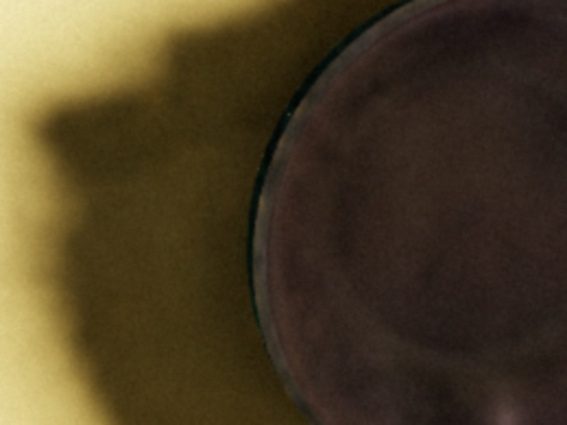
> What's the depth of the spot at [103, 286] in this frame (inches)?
14.0
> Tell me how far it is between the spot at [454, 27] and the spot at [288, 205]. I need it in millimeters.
55
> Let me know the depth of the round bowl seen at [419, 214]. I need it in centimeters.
34.8
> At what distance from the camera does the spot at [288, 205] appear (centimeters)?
33.3
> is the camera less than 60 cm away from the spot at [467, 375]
yes
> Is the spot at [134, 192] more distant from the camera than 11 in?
yes
